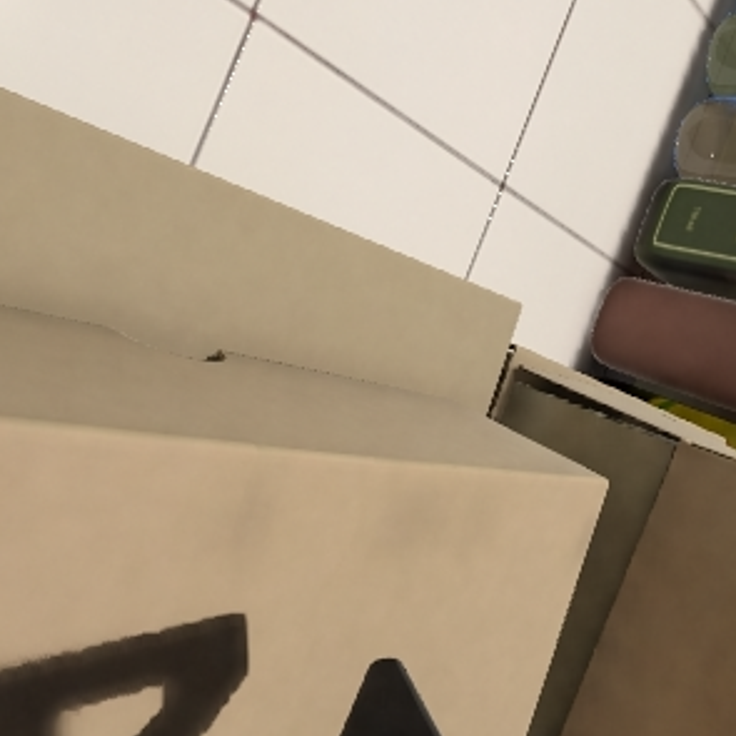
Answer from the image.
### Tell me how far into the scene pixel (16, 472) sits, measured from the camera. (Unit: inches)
4.4

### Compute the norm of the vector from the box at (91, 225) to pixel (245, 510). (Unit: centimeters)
8.0

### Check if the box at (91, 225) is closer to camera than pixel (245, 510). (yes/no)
no

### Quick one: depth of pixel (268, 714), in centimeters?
15.9

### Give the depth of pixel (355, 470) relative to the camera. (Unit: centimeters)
15.4

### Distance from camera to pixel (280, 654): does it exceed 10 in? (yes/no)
no

